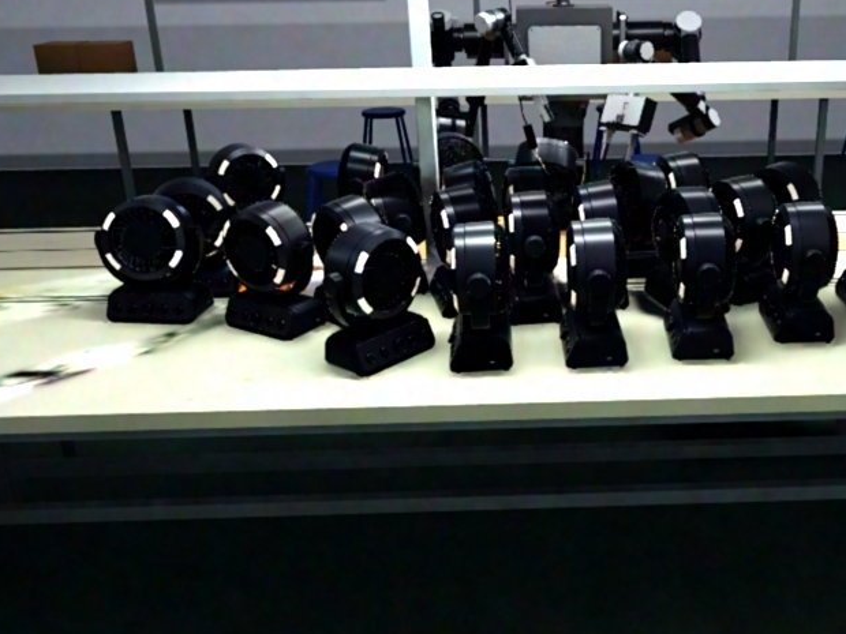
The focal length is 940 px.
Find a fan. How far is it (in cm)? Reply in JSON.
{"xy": [380, 296], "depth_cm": 177.5}
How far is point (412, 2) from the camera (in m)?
2.15
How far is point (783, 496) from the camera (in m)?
2.39
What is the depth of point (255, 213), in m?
1.89
